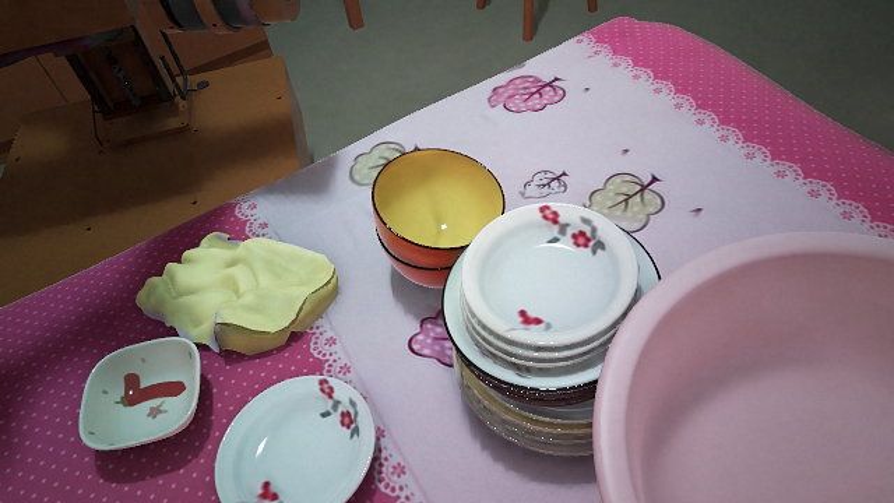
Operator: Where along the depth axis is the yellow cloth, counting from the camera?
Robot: 63.6cm
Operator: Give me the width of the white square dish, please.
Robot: 10.5cm
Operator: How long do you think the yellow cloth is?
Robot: 20.6cm
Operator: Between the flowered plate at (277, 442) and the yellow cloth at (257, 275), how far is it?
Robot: 18.0cm
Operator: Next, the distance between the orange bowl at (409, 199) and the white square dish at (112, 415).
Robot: 34.7cm
